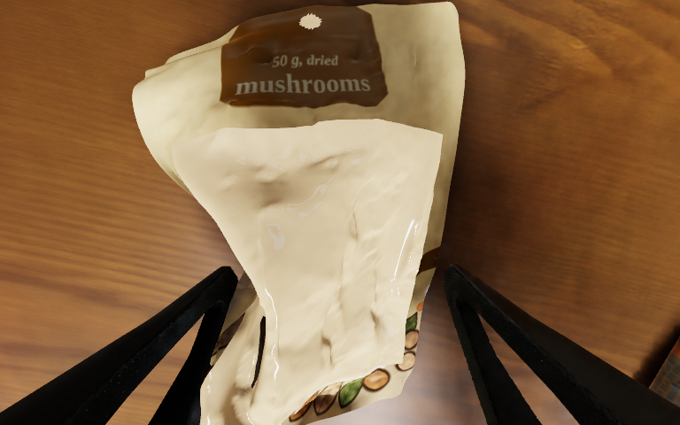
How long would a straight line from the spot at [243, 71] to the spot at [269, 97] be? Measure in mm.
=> 19 mm
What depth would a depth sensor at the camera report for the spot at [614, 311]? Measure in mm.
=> 137 mm
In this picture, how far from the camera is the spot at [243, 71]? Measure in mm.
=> 79 mm
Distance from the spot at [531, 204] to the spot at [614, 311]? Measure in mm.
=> 101 mm
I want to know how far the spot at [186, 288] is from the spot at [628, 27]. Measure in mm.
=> 284 mm
